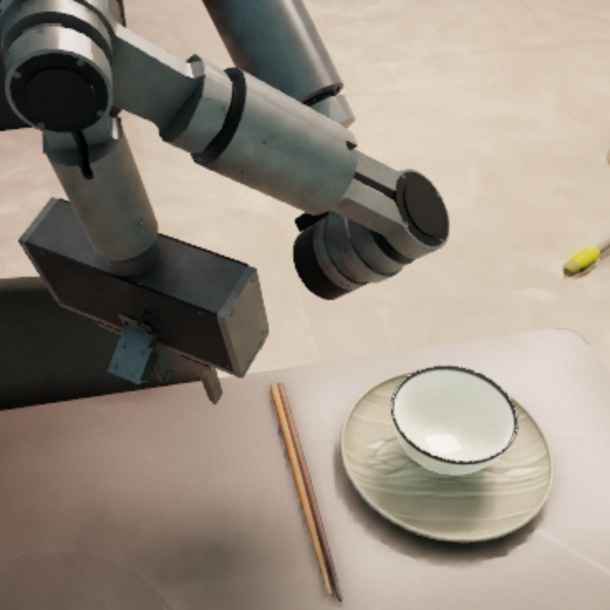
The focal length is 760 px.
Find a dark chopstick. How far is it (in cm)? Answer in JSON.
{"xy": [292, 430], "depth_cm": 74.8}
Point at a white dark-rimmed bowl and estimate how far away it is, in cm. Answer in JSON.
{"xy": [431, 401], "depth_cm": 74.5}
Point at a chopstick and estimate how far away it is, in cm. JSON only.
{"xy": [272, 390], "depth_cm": 78.2}
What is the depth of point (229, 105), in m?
0.429
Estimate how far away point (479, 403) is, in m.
0.734
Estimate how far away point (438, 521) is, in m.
0.683
